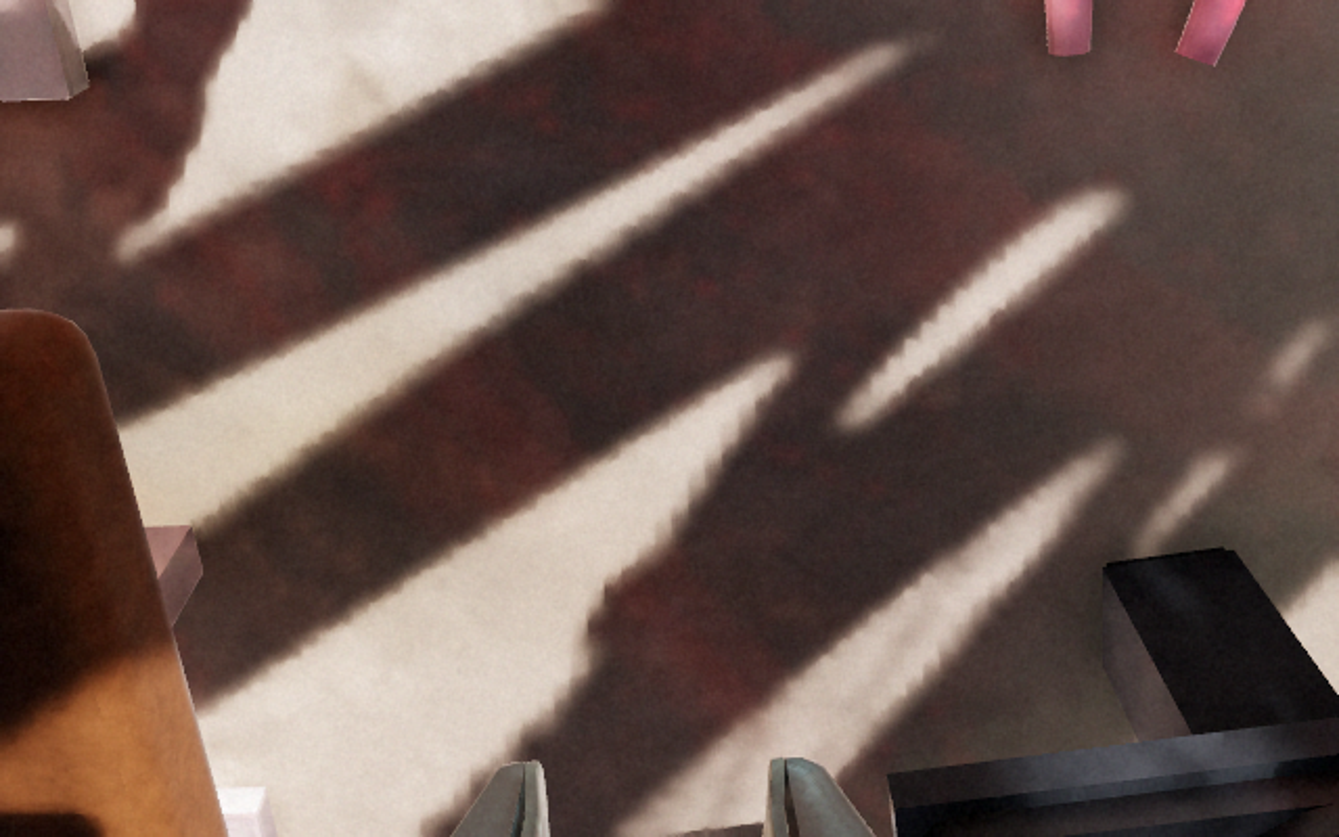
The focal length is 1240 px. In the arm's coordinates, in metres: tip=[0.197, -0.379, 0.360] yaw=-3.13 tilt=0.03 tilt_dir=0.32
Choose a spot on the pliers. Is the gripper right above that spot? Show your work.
Pliers: pixel (1206, 32)
Where the gripper would land: (662, 75)
Gap right in the image: about 0.139 m
Gap up in the image: about 0.011 m
Image right, in the arm's axes = (cos(yaw), sin(yaw)) = (cos(-3.13), sin(-3.13)) = (-1.000, -0.012)
Image up, in the arm's axes = (-sin(yaw), cos(yaw)) = (0.012, -1.000)
Move = gap right * image right + gap up * image up = 0.139 * (-1.000, -0.012) + 0.011 * (0.012, -1.000) = (-0.139, -0.013) m
Target = tip + move = (0.197, -0.379) + (-0.139, -0.013) = (0.058, -0.392) m
Distance to move = sqrt((-0.139)^2 + (-0.013)^2) = 0.140 m
Lined up (within 0.02 m)? 0.140 >= 0.02, so no
